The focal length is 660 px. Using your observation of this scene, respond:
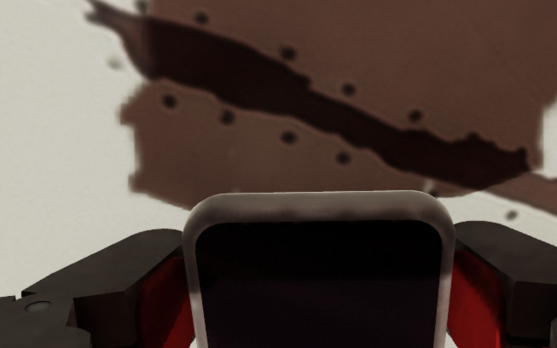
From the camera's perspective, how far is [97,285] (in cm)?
17.4

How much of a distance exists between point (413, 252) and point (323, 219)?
2.7 cm

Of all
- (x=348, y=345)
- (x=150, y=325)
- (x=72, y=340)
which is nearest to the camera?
(x=72, y=340)

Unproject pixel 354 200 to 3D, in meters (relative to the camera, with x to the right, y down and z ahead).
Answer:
(0.021, 0.007, 0.179)

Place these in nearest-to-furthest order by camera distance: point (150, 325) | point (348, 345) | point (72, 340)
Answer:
1. point (72, 340)
2. point (150, 325)
3. point (348, 345)

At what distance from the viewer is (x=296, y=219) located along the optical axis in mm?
179

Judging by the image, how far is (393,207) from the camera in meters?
0.177

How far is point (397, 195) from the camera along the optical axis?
18.0 cm

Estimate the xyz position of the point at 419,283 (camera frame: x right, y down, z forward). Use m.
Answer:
(0.041, 0.032, 0.187)

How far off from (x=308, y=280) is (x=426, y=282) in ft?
0.111

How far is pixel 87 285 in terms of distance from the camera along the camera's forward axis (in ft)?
0.572

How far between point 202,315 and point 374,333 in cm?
5.2

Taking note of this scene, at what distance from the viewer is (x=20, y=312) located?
6.22 inches

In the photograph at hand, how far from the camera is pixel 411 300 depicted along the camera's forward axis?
0.190 metres

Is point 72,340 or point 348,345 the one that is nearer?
point 72,340

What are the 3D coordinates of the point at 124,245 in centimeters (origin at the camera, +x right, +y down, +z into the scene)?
(-4.6, 2.2, 20.1)

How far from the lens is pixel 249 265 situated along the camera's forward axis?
7.35 inches

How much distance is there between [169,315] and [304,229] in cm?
4.6

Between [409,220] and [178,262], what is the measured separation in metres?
0.068

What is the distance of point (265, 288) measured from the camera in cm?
19.1

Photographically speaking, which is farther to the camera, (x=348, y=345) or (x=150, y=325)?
(x=348, y=345)
